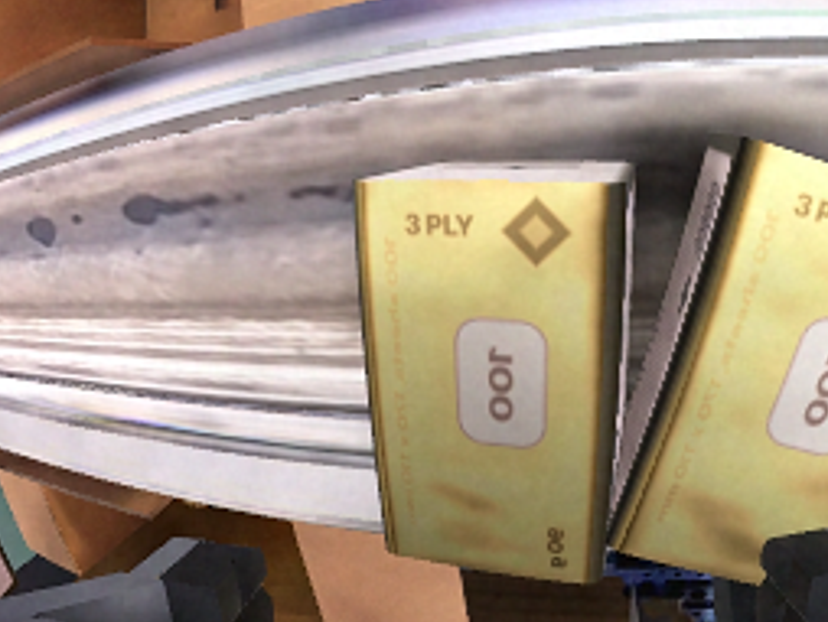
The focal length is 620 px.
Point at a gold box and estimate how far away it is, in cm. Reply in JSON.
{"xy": [444, 245], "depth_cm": 15.0}
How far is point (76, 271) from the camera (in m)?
0.291
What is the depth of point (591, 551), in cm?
16.3
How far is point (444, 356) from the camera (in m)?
0.157
